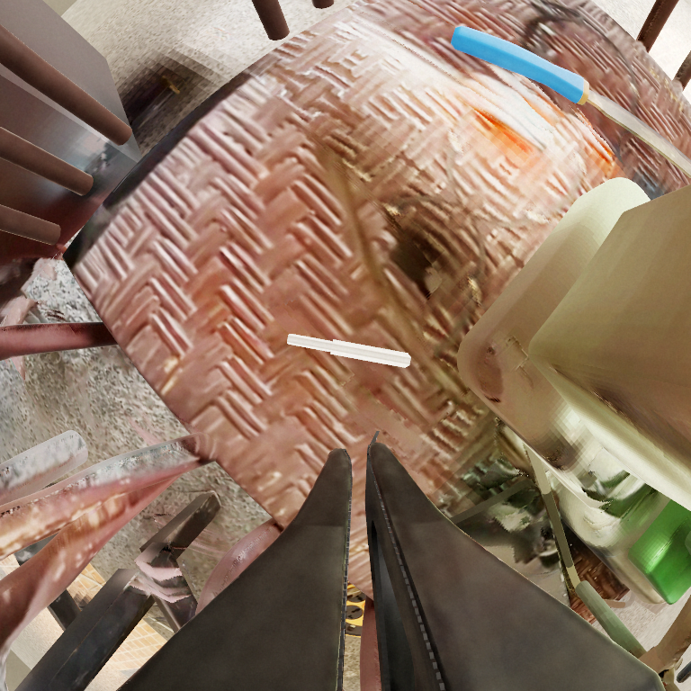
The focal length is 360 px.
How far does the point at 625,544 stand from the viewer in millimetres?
145

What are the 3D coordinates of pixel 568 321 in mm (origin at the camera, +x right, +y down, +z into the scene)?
(89, -10, 123)

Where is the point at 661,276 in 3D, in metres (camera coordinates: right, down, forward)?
(0.101, -0.022, 0.080)

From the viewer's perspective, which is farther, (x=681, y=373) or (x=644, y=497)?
(x=644, y=497)

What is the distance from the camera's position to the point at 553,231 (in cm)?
17.4

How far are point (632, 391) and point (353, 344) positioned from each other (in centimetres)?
13.4

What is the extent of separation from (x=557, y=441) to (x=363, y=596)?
53.2 cm

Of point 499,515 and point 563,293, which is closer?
point 563,293

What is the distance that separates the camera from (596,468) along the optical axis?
145 mm

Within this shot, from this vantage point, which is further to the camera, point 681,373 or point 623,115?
point 623,115

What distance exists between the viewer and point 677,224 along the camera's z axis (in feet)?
0.28

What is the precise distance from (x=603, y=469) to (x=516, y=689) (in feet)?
0.59

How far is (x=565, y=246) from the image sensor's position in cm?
14.3

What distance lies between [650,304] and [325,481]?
104mm

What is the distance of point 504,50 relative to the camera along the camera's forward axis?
156 millimetres

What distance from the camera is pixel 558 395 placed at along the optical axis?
0.473ft

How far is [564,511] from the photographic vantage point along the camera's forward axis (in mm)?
179
